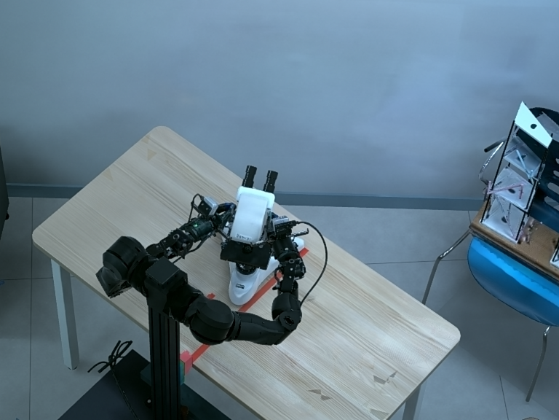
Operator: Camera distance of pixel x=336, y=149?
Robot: Approximately 5.54 metres.
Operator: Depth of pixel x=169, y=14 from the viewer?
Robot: Approximately 5.00 metres.
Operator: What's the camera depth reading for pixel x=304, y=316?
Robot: Approximately 4.61 metres.
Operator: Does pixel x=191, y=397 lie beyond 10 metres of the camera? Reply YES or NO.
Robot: NO.
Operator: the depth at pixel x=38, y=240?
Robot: Approximately 4.73 metres.
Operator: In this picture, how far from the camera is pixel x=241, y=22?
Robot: Approximately 5.03 metres.
